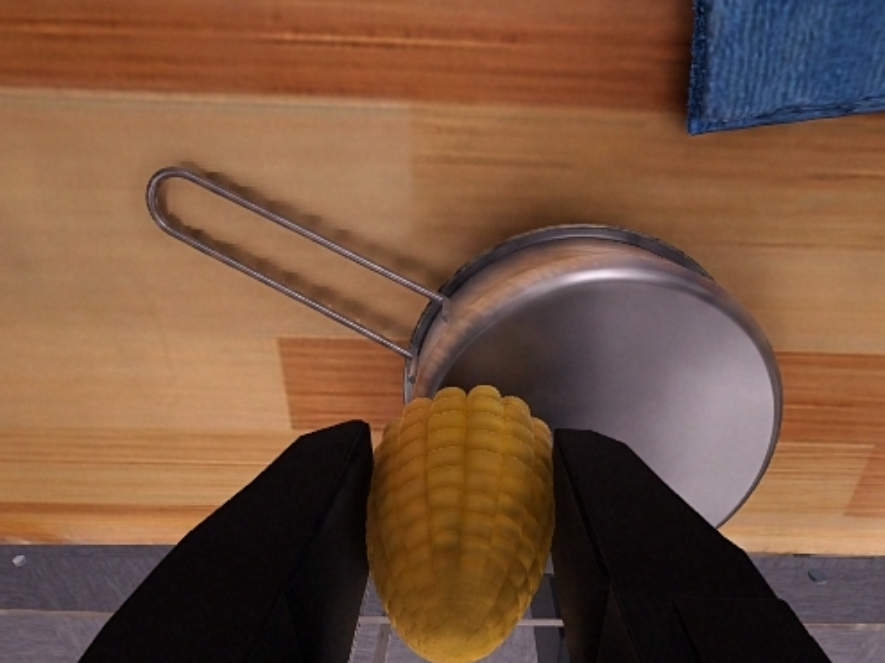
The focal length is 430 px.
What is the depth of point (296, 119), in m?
0.10
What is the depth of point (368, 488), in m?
0.07
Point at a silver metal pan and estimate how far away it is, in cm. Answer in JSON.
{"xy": [592, 294], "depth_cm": 9.0}
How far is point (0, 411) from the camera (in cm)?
13.4
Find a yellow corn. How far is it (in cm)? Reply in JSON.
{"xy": [477, 538], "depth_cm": 5.6}
